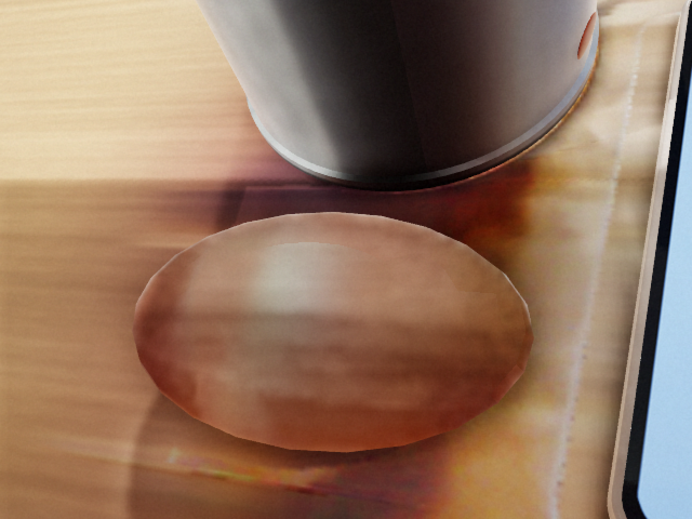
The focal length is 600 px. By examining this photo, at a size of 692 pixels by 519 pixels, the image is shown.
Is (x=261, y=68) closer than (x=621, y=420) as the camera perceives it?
No

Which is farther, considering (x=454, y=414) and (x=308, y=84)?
(x=308, y=84)

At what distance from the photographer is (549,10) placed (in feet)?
0.544

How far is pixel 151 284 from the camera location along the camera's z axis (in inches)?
7.31

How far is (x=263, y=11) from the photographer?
0.156 meters

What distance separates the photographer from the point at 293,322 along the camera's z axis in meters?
0.157

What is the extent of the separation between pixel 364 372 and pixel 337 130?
0.264 ft

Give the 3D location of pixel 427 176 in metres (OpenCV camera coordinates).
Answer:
(0.027, -0.028, 0.203)

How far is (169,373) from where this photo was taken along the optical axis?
0.168 meters

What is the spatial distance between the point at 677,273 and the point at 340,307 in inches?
3.55

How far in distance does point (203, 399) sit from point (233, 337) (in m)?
0.018

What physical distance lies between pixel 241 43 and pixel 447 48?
6.0 cm

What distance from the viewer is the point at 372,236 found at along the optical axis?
16.8cm

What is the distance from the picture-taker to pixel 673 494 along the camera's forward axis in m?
0.137

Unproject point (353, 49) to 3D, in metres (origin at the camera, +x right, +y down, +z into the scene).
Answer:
(0.002, -0.055, 0.159)

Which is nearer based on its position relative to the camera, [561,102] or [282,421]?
[282,421]

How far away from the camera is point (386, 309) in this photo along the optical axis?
0.503 ft
